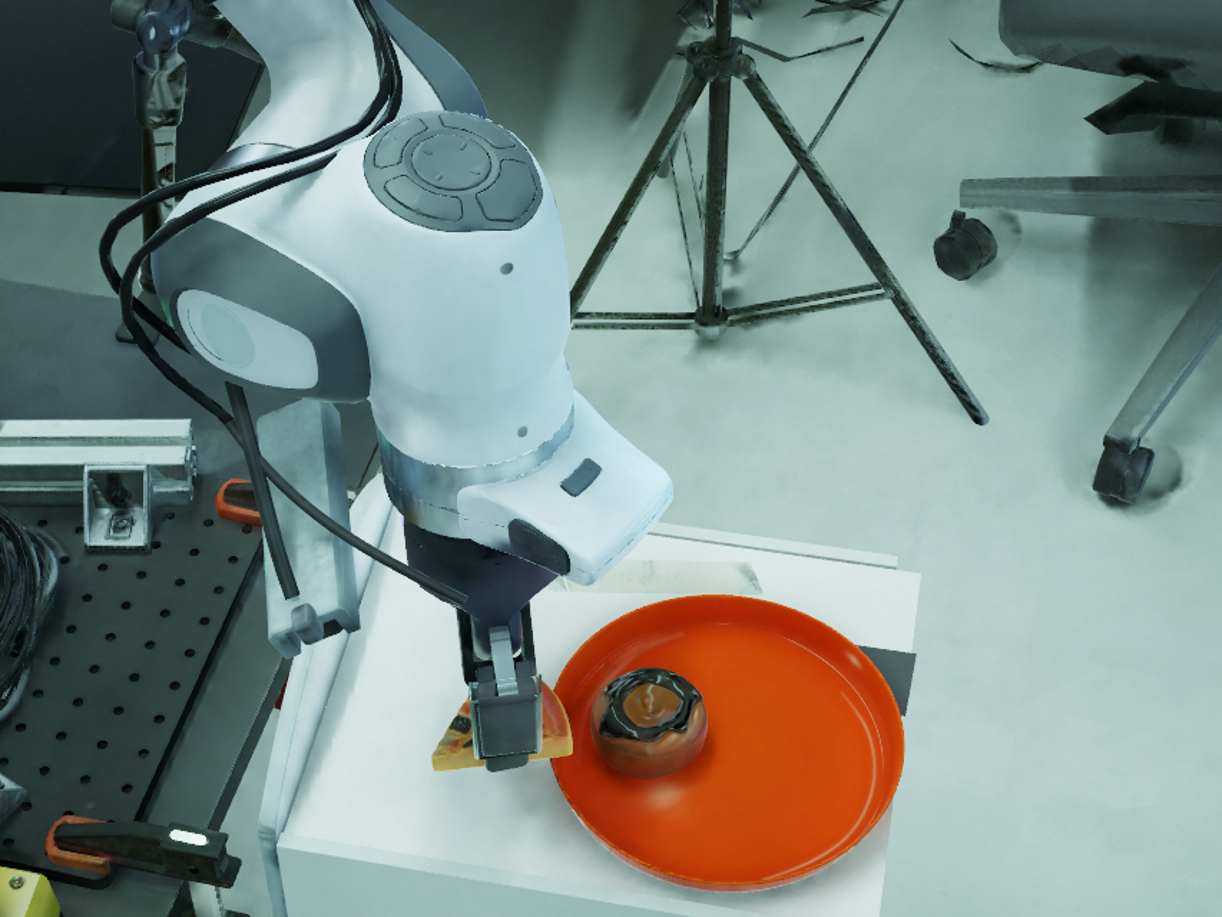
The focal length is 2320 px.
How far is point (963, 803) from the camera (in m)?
2.163
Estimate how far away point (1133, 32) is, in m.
2.211
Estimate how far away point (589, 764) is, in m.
1.193
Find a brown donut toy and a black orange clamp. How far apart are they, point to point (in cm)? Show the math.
Brown donut toy: at (666, 722), depth: about 117.6 cm
Black orange clamp: at (179, 848), depth: about 124.2 cm
Offset in the image plane: about 26.6 cm
Depth offset = 124.2 - 117.6 = 6.6 cm
Distance = sqrt(offset in the image plane^2 + depth offset^2) = sqrt(26.6^2 + 6.6^2) = 27.4 cm
